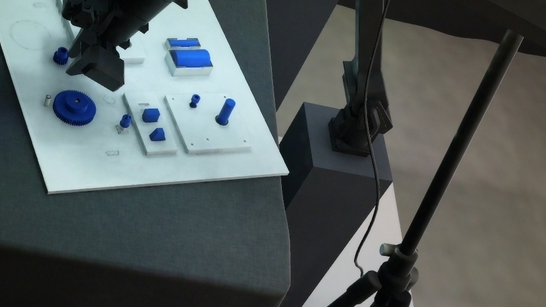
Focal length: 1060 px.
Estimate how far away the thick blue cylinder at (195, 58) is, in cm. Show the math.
Real size ~ 5.9 cm
Edges: (173, 58), (210, 58)
Size in the image = 210 - 173 = 37 px
Distance from the camera = focal length * real size / size in the image = 1060 * 5.9 / 37 = 169.0 cm
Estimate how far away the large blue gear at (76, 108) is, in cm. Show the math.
Real size ~ 6.2 cm
Edges: (53, 102), (95, 113)
Size in the image = sqrt((95 - 53)**2 + (113 - 102)**2) = 43 px
Distance from the camera = focal length * real size / size in the image = 1060 * 6.2 / 43 = 152.8 cm
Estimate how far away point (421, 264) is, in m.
2.676
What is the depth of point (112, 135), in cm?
154.4
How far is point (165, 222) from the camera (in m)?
1.485
